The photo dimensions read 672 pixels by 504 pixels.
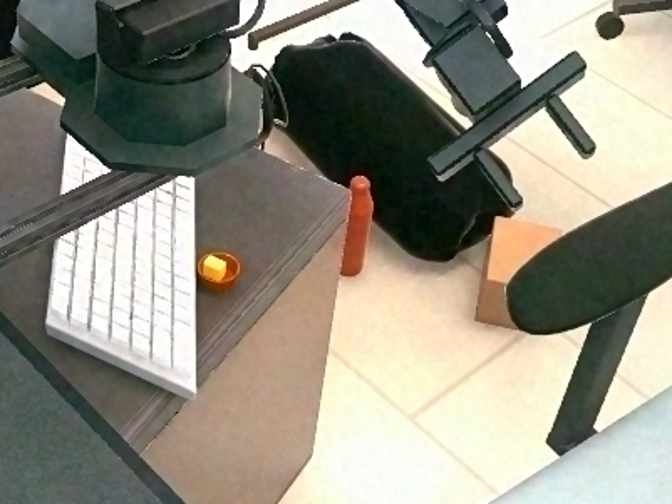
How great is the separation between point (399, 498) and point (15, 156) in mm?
709

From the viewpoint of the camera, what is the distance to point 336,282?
1404 mm

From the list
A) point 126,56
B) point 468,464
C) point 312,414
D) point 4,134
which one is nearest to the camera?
point 126,56

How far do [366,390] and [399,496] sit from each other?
0.613 feet

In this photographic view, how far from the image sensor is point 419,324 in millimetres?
1877

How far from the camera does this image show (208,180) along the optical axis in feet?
4.291

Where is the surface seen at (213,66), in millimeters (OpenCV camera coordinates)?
(-91, -138, 883)

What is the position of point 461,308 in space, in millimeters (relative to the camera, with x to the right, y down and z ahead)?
(201, 91, 1910)

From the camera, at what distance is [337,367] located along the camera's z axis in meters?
1.796

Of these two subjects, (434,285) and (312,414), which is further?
(434,285)

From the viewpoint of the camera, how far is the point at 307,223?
1274 millimetres

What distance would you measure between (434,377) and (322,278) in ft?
1.659

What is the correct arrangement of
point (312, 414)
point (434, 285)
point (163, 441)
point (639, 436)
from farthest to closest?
1. point (434, 285)
2. point (312, 414)
3. point (639, 436)
4. point (163, 441)

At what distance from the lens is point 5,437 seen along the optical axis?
734 millimetres

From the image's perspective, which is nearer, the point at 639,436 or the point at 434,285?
the point at 639,436

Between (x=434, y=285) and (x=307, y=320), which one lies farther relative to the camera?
(x=434, y=285)

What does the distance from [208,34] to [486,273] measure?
1026 millimetres

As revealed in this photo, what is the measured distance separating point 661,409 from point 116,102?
65.4cm

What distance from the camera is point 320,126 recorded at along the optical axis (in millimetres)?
2007

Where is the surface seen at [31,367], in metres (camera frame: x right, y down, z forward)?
(-0.199, 0.075, 0.775)

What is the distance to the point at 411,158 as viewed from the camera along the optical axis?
1.903m

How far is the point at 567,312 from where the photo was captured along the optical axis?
3.359ft

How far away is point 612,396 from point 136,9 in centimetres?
118.0
